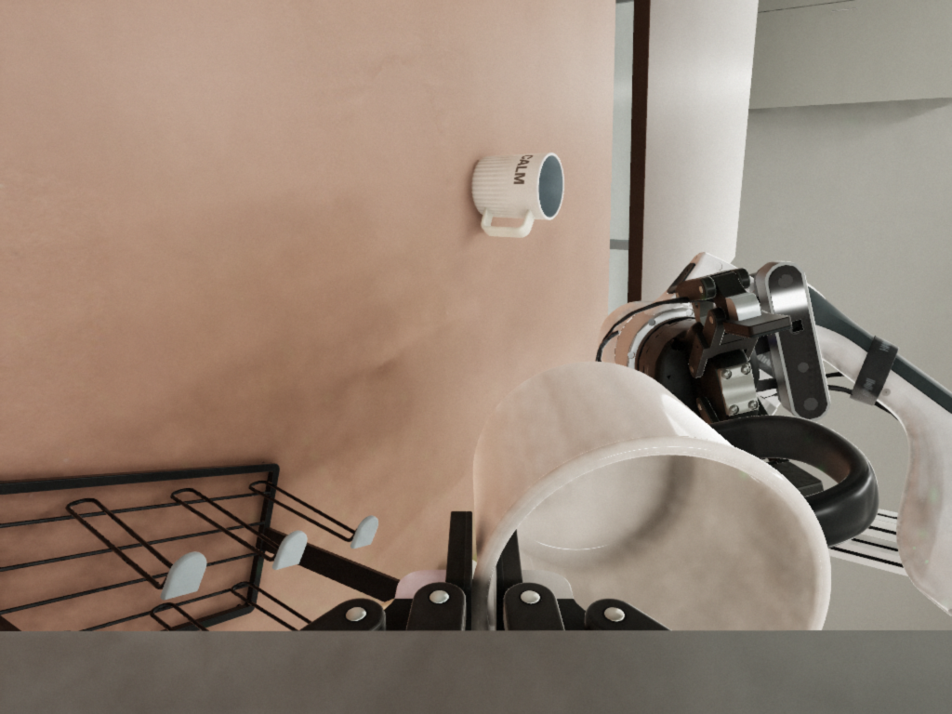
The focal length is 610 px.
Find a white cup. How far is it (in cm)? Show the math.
Pixel: (494, 185)
Opposite edges: (473, 198), (563, 193)
Apparent span = sqrt((563 - 473)^2 + (198 - 193)^2) = 90 px
True span ≈ 11.7 cm
Distance = focal length * true span / apparent span = 610 * 11.7 / 90 = 79.3 cm
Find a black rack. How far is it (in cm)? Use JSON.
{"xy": [367, 582], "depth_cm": 47.8}
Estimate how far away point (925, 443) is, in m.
0.488
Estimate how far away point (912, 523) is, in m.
0.483
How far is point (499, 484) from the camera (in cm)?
17.5
